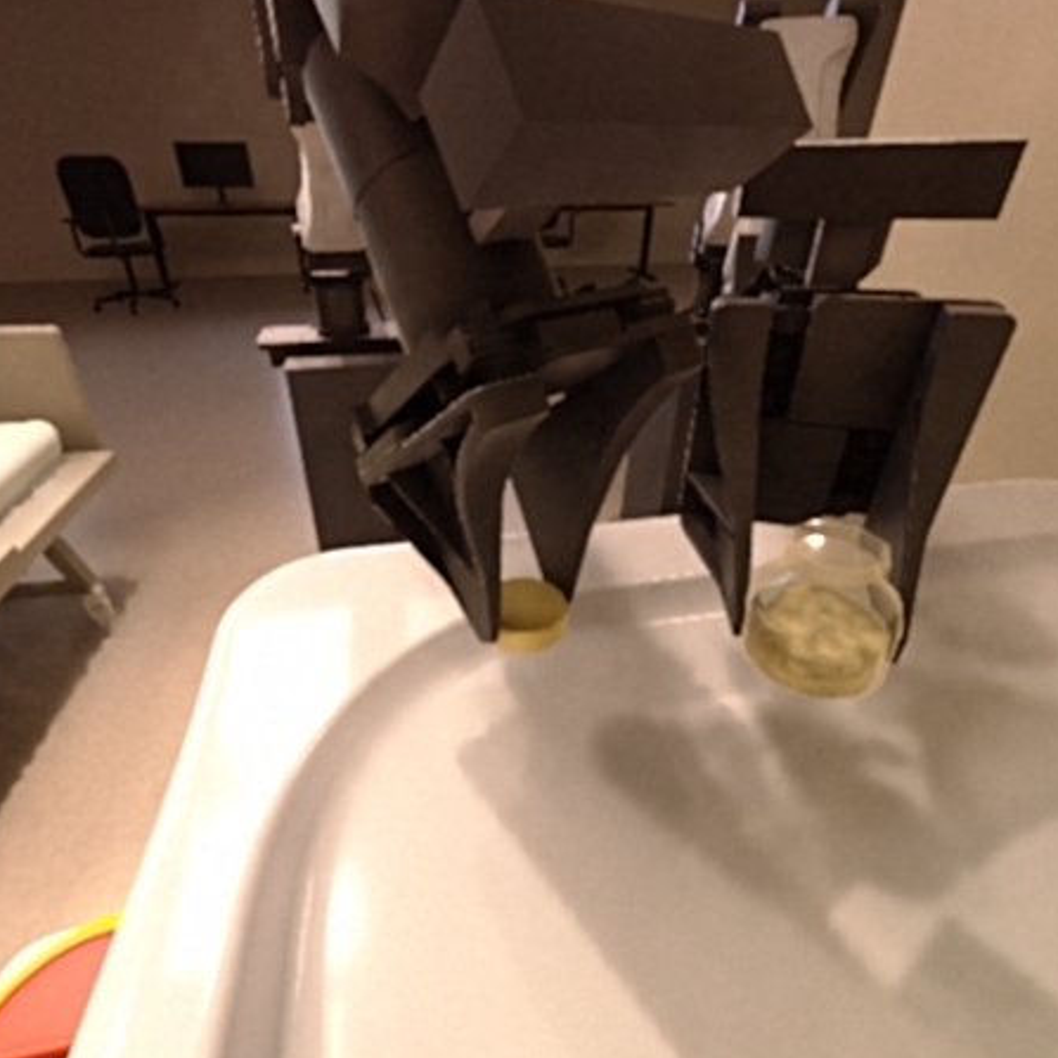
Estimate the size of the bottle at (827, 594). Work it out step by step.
True size ≈ 5.9 cm
Edge pixels: (809, 695), (840, 523)
Apparent size = √((840 − 809)² + (695 − 523)²) = 175 px
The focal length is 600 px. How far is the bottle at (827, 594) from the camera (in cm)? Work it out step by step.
Distance from the camera = focal length × true size / apparent size = 600 × 5.9 / 175 = 20.2 cm
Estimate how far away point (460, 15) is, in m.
0.104
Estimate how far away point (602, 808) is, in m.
0.225
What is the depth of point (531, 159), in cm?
11.2
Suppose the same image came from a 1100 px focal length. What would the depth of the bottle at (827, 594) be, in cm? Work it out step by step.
Distance from the camera = focal length × true size / apparent size = 1100 × 5.9 / 175 = 37.1 cm
